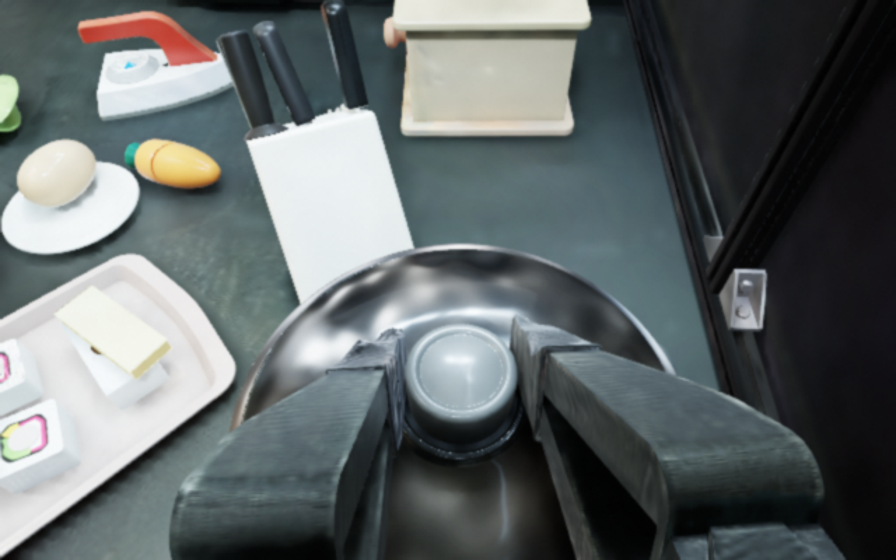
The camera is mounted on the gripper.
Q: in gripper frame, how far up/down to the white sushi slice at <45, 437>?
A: down: 6.3 in
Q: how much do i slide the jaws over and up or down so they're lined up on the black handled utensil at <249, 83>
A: left: 3.6 in, up: 0.5 in
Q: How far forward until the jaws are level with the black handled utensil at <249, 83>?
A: roughly 8.1 in
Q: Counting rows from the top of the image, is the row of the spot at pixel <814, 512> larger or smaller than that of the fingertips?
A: larger
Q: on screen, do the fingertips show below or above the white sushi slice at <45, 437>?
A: above
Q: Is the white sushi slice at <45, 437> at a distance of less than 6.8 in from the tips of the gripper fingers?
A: no
